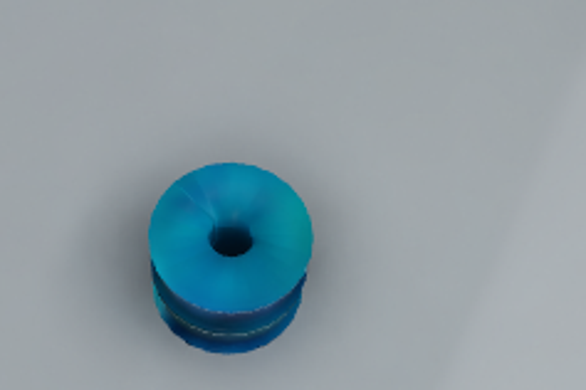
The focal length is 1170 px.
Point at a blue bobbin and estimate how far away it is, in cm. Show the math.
Position in the image: (226, 265)
Edges: (231, 163), (231, 355)
Size in pixels = 355 − 163 = 192 px
Real size ≈ 2.6 cm
Depth = focal length × real size ÷ size in pixels = 1170 × 2.6 ÷ 192 = 15.8 cm
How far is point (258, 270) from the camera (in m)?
0.145
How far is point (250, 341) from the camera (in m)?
0.157
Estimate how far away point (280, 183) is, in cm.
15.0
